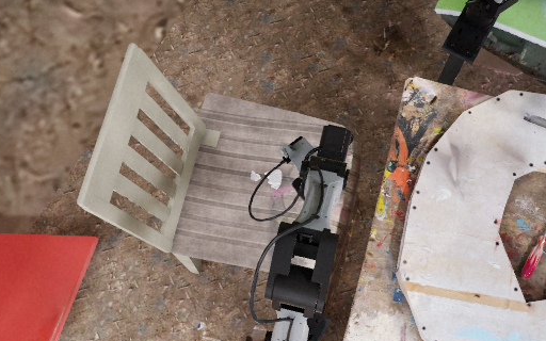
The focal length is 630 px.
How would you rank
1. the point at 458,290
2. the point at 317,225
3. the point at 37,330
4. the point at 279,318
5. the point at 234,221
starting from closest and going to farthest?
1. the point at 317,225
2. the point at 279,318
3. the point at 458,290
4. the point at 234,221
5. the point at 37,330

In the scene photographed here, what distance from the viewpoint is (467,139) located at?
1386 mm

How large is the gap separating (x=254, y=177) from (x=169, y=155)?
217mm

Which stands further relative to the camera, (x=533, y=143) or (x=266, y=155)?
(x=266, y=155)

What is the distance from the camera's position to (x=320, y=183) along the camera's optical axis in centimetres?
105.1

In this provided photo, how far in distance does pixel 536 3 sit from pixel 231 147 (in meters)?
0.84

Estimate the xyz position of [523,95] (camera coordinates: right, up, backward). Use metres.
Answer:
(0.558, 0.168, -1.409)

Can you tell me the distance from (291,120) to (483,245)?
548 millimetres

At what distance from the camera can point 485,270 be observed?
130.4 cm

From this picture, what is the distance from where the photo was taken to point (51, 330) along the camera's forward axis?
1759 millimetres

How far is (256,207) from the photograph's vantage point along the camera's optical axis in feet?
5.03

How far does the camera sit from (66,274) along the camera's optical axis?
179.9 centimetres

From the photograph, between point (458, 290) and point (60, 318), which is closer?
point (458, 290)

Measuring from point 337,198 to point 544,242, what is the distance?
1.731ft

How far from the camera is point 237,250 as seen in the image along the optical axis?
148.9 centimetres

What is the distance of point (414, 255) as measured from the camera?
1319 millimetres

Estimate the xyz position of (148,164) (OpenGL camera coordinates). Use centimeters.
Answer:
(-26.9, 1.3, -136.5)
